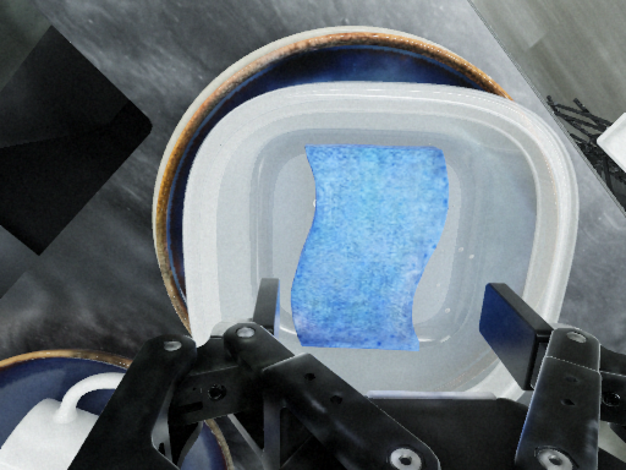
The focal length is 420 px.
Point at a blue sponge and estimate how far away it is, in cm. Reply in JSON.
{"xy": [336, 293], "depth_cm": 23.2}
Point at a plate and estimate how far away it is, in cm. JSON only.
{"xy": [197, 105], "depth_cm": 22.0}
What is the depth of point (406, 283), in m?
0.229
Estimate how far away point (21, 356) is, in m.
0.283
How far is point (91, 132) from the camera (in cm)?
90.7
